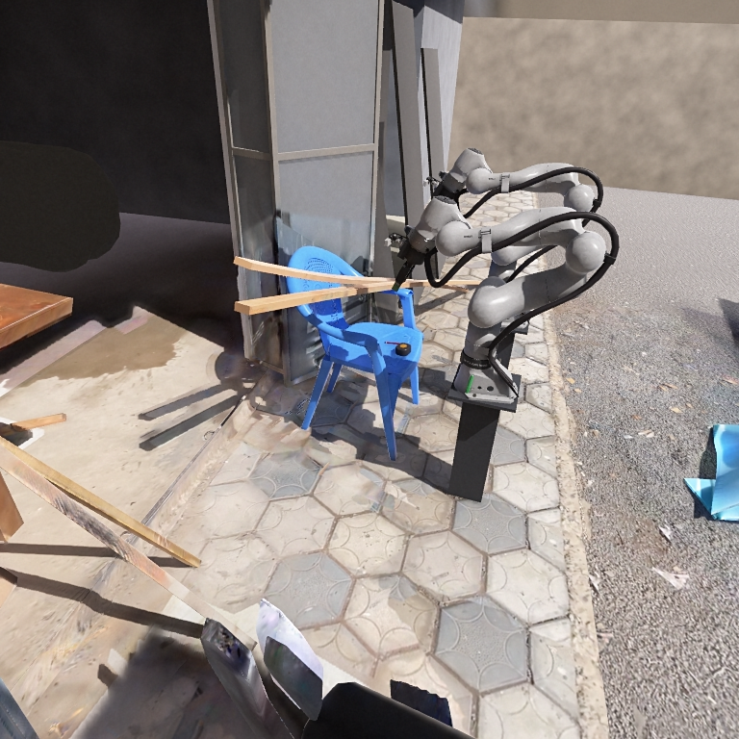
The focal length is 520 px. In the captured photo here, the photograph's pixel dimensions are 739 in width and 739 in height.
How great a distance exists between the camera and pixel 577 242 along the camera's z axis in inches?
57.02

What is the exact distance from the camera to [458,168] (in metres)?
2.12

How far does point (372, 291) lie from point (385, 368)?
31.6cm

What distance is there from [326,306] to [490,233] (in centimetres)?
97.6

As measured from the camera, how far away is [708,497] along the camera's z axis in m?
2.21

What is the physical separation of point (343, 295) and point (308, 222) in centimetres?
68.6

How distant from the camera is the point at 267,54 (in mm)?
1919

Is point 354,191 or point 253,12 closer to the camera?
point 253,12

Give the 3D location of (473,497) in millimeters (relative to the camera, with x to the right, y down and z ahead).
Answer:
(419, 516, 2079)

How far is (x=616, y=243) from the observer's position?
4.739 ft

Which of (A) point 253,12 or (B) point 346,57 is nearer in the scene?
(A) point 253,12

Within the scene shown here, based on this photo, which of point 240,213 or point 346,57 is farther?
point 240,213

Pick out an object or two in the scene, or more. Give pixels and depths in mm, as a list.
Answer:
- blue plastic chair (344, 339): 1998 mm
- narrow wooden plank (277, 301): 1480 mm
- long weathered timber (117, 545): 1118 mm
- long yellowish timber (141, 531): 1471 mm

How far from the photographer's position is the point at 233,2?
1.92 meters

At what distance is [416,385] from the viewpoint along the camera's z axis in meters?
2.59

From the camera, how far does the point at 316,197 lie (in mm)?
2339

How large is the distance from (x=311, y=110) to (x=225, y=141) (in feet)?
1.30

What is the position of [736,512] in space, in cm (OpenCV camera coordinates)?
(151.1, 58.8, 213.2)
